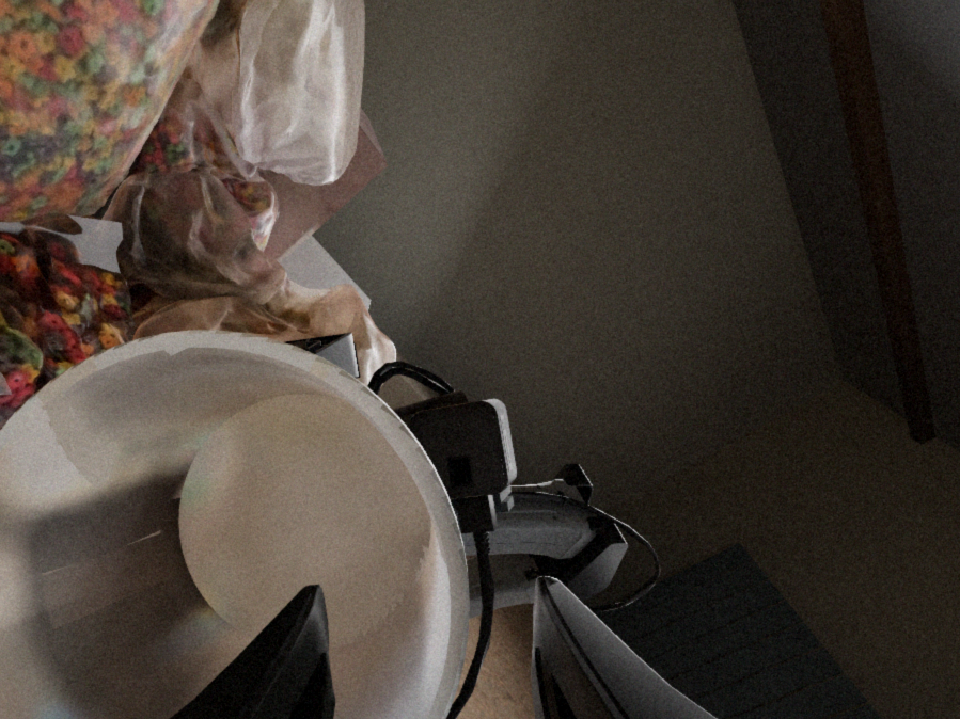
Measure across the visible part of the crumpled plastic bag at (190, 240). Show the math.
Actual span ~ 20.2 cm
Edge pixels: (116, 259), (251, 225)
Apparent span = sqrt((251 - 116)**2 + (259 - 225)**2) = 139 px
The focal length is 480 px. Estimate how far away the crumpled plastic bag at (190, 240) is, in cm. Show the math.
Distance from the camera = focal length * actual span / apparent span = 480 * 20.2 / 139 = 69.8 cm
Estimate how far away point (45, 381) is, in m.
0.441
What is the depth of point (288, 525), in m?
0.165
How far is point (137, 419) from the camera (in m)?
0.125
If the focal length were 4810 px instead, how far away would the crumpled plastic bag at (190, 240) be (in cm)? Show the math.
Distance from the camera = focal length * actual span / apparent span = 4810 * 20.2 / 139 = 699.0 cm
